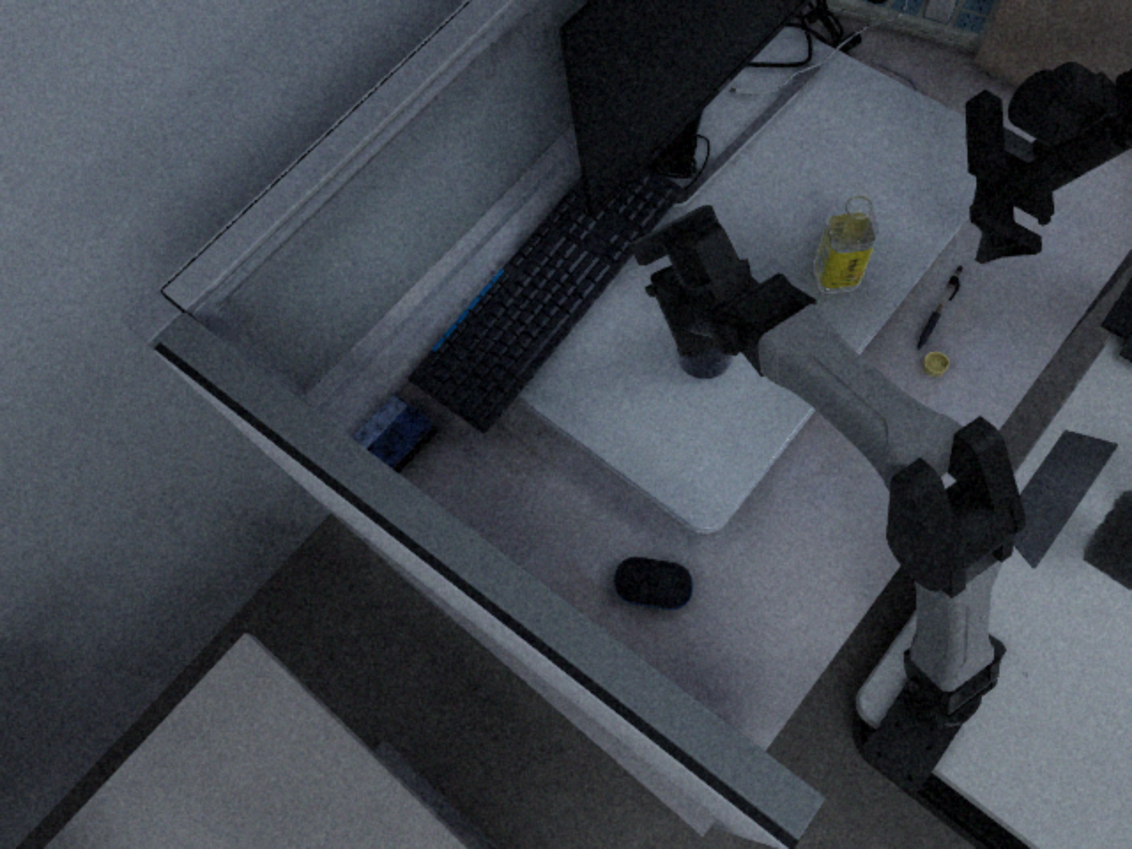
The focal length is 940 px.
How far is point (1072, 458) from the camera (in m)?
1.160
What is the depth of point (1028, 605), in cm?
109.6
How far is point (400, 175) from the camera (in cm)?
101.3
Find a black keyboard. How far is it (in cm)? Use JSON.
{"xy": [506, 329], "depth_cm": 122.3}
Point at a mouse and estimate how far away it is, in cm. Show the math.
Location: (655, 579)
Edge pixels: (614, 577), (693, 590)
Apparent size = √((693 − 614)² + (590 − 577)²) = 80 px
Real size ≈ 9.5 cm
Distance = focal length × real size ÷ apparent size = 940 × 9.5 ÷ 80 = 111.6 cm
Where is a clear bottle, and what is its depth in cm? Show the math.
Location: (851, 230)
Edge pixels: (822, 235), (873, 250)
Apparent size = √((873 − 822)² + (250 − 235)²) = 53 px
Real size ≈ 6.3 cm
Distance = focal length × real size ÷ apparent size = 940 × 6.3 ÷ 53 = 111.7 cm
